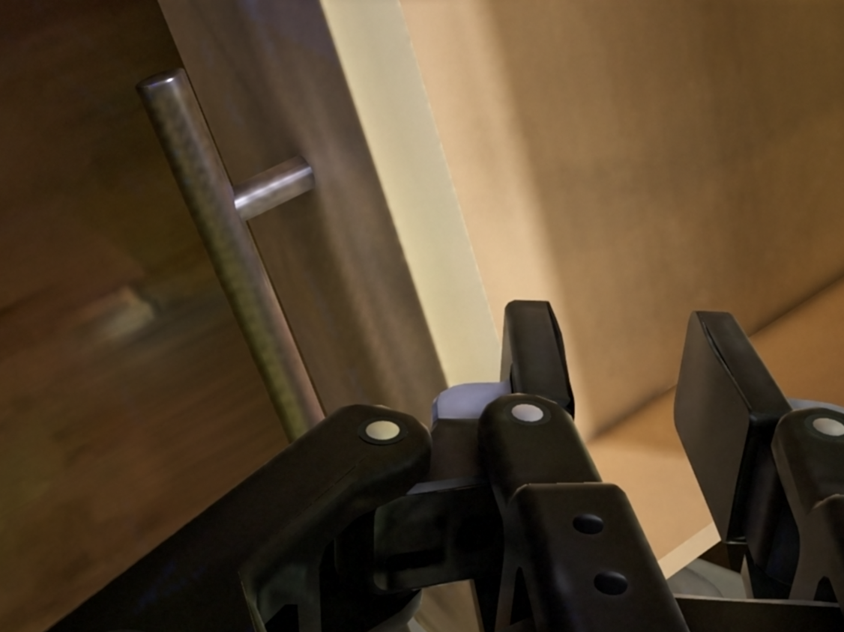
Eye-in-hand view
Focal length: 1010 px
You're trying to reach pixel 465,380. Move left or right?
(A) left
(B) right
A

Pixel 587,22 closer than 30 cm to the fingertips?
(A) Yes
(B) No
A

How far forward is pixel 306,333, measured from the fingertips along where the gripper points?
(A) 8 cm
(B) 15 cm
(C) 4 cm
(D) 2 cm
B

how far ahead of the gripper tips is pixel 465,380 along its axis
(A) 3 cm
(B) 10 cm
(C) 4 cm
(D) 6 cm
D

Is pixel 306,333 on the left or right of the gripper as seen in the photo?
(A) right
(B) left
B

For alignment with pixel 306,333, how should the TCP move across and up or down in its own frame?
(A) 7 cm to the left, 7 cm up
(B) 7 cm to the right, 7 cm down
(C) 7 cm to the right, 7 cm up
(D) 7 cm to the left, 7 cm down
D

